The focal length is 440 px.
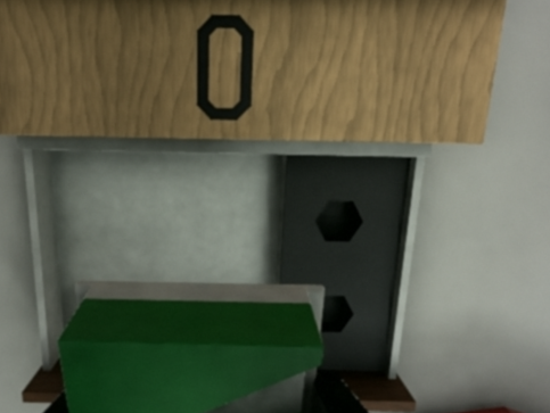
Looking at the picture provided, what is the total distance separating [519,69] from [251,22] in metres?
0.12

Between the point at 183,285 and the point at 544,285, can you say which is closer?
the point at 183,285

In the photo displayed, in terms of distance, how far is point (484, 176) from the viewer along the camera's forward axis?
0.618ft

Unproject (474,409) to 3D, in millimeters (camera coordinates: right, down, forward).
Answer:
(90, 93, 210)

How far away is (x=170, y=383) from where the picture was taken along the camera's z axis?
0.248 ft

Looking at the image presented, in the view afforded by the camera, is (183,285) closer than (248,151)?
Yes

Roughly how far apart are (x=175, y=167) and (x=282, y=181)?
40 millimetres

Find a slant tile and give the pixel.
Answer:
(141, 396)

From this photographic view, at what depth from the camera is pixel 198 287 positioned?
0.09 metres

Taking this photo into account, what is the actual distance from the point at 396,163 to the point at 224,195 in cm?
6.2

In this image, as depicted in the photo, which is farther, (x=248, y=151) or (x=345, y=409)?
(x=248, y=151)

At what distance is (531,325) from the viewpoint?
204 mm

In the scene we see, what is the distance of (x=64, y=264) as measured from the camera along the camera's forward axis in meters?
0.17

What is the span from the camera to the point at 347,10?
123 millimetres

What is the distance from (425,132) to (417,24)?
2.9cm

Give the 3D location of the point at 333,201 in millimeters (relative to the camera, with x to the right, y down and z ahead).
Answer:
(21, -1, 168)

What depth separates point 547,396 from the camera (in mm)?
212

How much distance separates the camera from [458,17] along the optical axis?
12.7 centimetres
